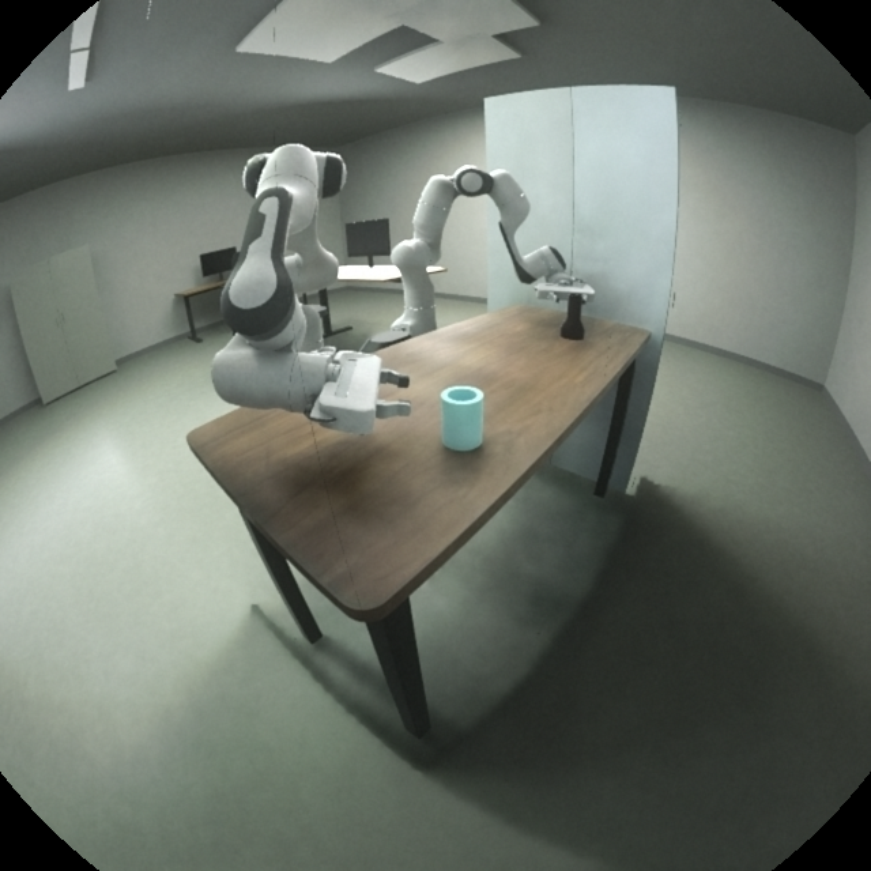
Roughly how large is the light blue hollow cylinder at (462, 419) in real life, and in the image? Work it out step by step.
Actual size ~ 10.0 cm
Edge pixels: (462, 386), (462, 450)
Apparent size = 450 - 386 = 64 px
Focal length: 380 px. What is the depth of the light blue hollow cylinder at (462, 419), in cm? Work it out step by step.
Distance = focal length * actual size / apparent size = 380 * 10.0 / 64 = 59.4 cm
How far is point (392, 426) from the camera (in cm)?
65.2
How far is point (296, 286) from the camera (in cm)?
89.7
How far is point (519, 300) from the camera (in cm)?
154.7
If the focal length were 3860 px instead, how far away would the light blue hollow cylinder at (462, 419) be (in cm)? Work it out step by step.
Distance = focal length * actual size / apparent size = 3860 * 10.0 / 64 = 603.1 cm
